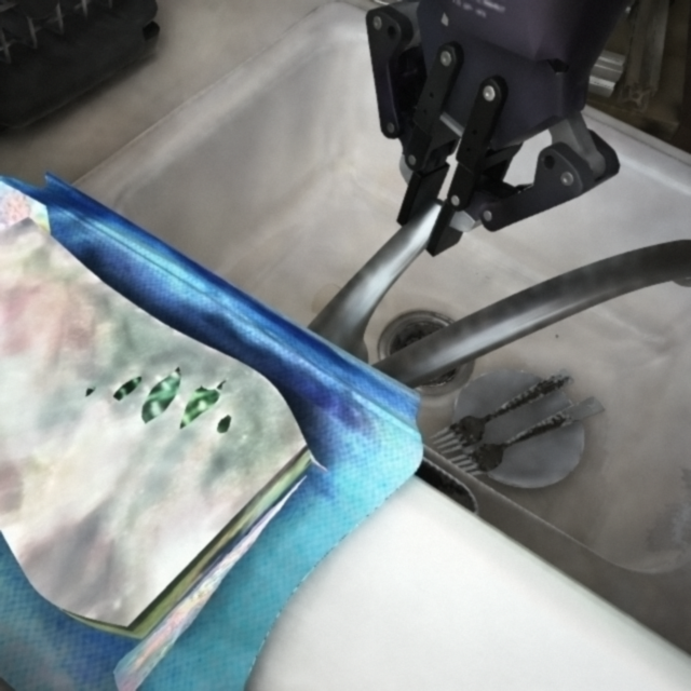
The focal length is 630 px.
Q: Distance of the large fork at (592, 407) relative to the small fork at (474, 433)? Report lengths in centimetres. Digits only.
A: 13.3
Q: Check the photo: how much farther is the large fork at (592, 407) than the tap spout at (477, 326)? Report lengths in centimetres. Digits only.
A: 27.7
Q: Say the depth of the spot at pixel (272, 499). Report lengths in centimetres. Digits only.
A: 16.5
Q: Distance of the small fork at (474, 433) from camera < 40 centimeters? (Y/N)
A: N
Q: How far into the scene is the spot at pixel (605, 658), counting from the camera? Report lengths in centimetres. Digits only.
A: 16.1
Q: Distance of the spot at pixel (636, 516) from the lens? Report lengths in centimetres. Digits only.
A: 55.6
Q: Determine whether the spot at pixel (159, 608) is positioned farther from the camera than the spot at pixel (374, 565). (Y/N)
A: N
